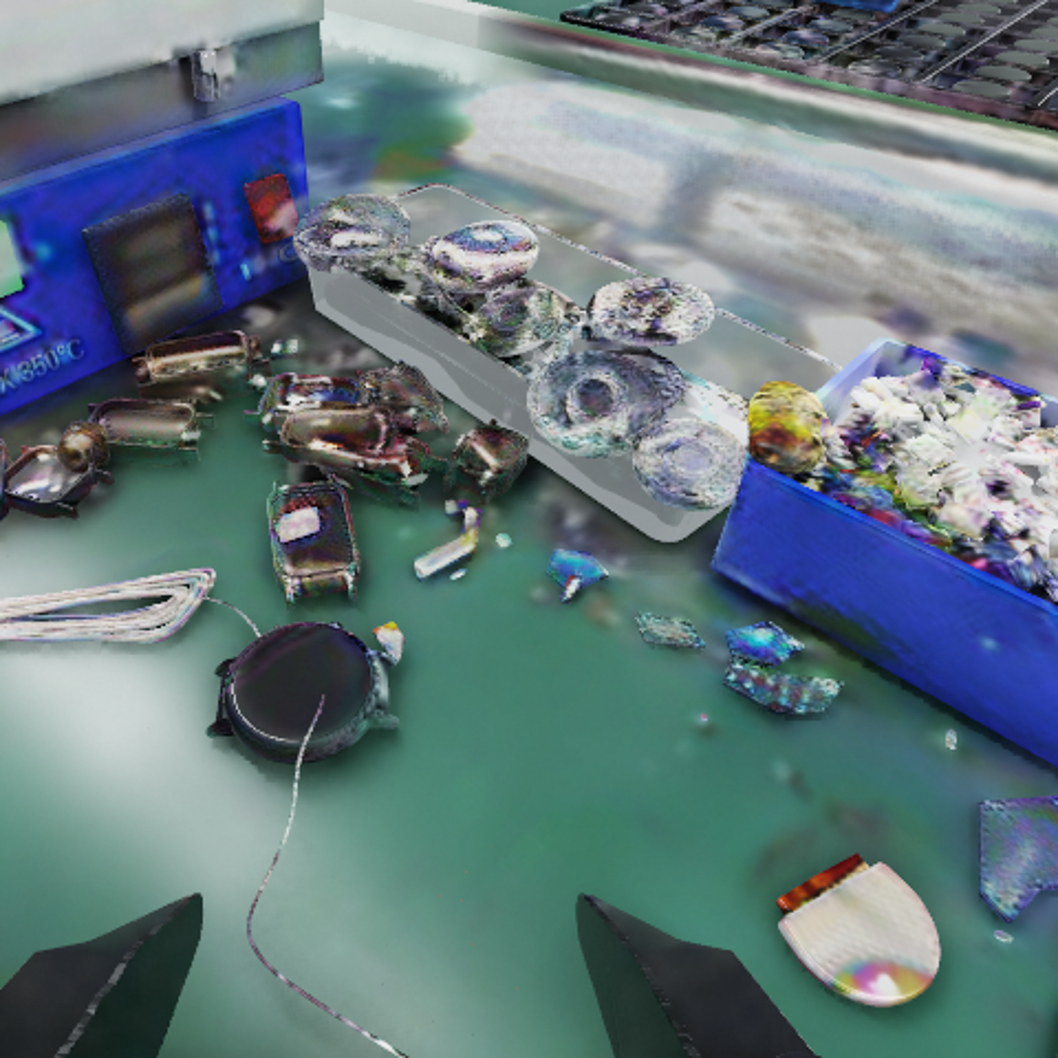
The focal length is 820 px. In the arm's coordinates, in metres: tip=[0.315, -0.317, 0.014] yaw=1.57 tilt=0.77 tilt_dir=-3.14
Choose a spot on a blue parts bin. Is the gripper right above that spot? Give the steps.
Blue parts bin: at (984, 673)
Spot straight below the gripper: (395, 1022)
Gap right in the image ≈ 0.164 m
Gap up in the image ≈ 0.082 m
Image right, in the arm's axes = (cos(yaw), sin(yaw)) = (cos(1.57), sin(1.57)) = (0.001, 1.000)
Image up, in the arm's axes = (-sin(yaw), cos(yaw)) = (-1.000, 0.001)
Move = gap right · image right + gap up · image up = 0.164 · (0.001, 1.000) + 0.082 · (-1.000, 0.001) = (-0.082, 0.164) m
Target = tip + move = (0.315, -0.317) + (-0.082, 0.164) = (0.233, -0.153) m
Distance to move = √((-0.082)² + 0.164²) = 0.183 m
Lined up (within 0.02 m)? 0.183 ≥ 0.02, so no
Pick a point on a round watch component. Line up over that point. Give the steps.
Round watch component: at (631, 314)
Spot straight below the gripper: (395, 1022)
Gap right in the image ≈ 0.092 m
Gap up in the image ≈ 0.240 m
Image right, in the arm's axes = (cos(yaw), sin(yaw)) = (cos(1.57), sin(1.57)) = (0.001, 1.000)
Image up, in the arm's axes = (-sin(yaw), cos(yaw)) = (-1.000, 0.001)
Move = gap right · image right + gap up · image up = 0.092 · (0.001, 1.000) + 0.240 · (-1.000, 0.001) = (-0.240, 0.092) m
Target = tip + move = (0.315, -0.317) + (-0.240, 0.092) = (0.075, -0.225) m
Distance to move = √((-0.240)² + 0.092²) = 0.257 m
Lined up before moving (within 0.02 m)? 0.257 ≥ 0.02, so no
